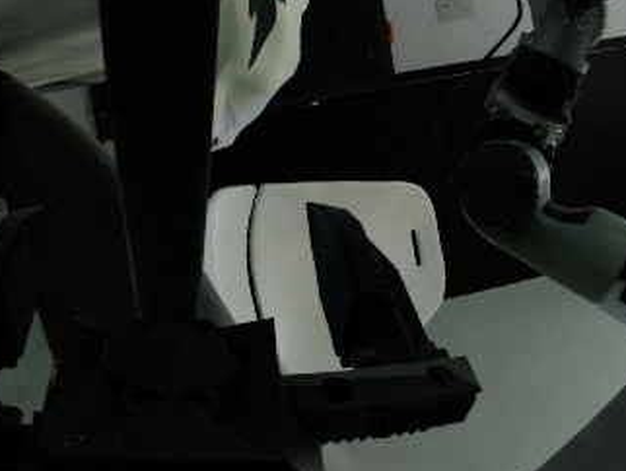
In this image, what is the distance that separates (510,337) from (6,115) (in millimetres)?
1780

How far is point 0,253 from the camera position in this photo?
0.120 meters

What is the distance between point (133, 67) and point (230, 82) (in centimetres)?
51.4

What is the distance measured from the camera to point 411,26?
1868 mm

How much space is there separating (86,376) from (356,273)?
6.9 centimetres

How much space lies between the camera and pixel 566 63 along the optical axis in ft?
1.202

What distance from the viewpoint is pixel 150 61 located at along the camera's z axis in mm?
94

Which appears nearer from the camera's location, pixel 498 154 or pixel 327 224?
pixel 327 224

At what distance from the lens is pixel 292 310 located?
99.9 cm

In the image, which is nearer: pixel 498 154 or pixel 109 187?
pixel 109 187

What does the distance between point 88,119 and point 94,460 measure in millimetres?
1478

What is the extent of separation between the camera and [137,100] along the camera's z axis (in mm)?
102

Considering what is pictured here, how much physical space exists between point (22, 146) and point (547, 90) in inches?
13.97

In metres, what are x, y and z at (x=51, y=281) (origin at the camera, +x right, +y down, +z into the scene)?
(-0.139, 0.029, 0.281)

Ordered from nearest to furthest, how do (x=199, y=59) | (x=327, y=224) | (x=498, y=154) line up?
(x=199, y=59), (x=327, y=224), (x=498, y=154)

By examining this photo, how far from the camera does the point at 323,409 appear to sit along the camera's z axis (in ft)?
0.314

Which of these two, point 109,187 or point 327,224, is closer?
point 327,224

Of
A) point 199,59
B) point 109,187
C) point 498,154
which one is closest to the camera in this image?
point 199,59

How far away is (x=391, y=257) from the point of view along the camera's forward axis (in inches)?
41.45

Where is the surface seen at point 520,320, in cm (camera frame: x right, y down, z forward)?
(73.3, 32.0, 189.3)

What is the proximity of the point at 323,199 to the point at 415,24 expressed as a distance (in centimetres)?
118.9

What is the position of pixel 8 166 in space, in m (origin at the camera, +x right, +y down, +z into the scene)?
(-0.173, -0.035, 0.284)

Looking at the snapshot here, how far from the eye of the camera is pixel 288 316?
99.6 centimetres
